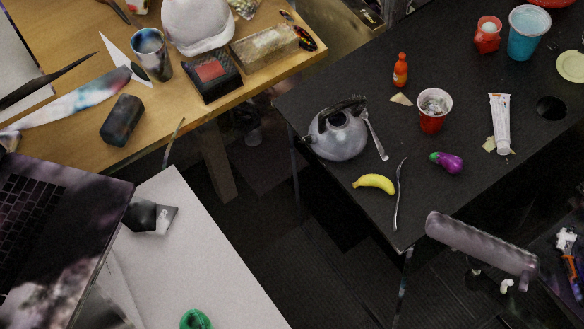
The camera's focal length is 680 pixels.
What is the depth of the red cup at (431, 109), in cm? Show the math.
True span ≈ 7.5 cm
Endpoints: (416, 100), (445, 117)
Span in the image = sqrt((445 - 416)^2 + (117 - 100)^2) = 34 px
Distance from the camera = focal length * true span / span in the image = 680 * 7.5 / 34 = 150.0 cm
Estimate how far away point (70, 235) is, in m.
1.137
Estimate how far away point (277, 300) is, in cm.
216.8
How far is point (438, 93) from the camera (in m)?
1.567
